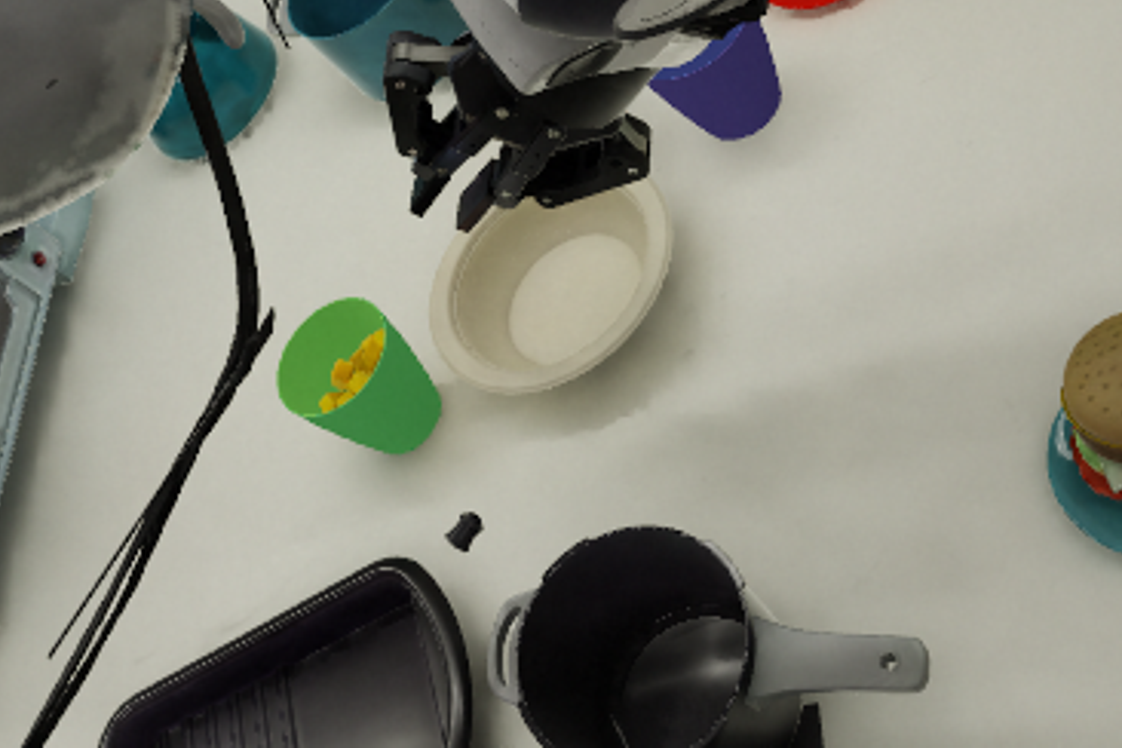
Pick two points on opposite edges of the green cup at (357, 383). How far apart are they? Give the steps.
Actual size ≈ 10.1 cm
Opposite edges: (299, 325), (419, 446)
Size in the image = √((419 - 299)² + (446 - 325)²) = 170 px
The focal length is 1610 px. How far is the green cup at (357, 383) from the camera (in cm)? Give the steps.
Distance = focal length · actual size / size in the image = 1610 · 10.1 / 170 = 95.7 cm
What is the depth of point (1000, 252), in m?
0.81
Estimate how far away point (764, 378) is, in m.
0.85
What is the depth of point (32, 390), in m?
1.20
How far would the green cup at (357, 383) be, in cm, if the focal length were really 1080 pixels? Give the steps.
Distance = focal length · actual size / size in the image = 1080 · 10.1 / 170 = 64.2 cm
